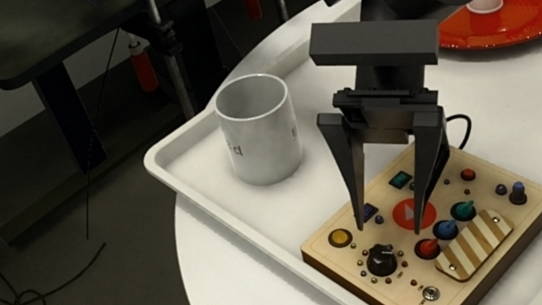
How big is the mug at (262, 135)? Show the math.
Actual size ≈ 12.4 cm
Endpoints: (243, 76), (278, 182)
Size in pixels = √((278 − 243)² + (182 − 76)²) = 112 px
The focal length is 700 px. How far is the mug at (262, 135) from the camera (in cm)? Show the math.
Depth = focal length × actual size / size in pixels = 700 × 12.4 / 112 = 77.5 cm
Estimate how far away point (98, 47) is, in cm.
239.6
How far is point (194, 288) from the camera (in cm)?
69.9
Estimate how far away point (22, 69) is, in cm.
81.2
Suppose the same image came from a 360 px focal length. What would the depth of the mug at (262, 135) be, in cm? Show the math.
Depth = focal length × actual size / size in pixels = 360 × 12.4 / 112 = 39.9 cm
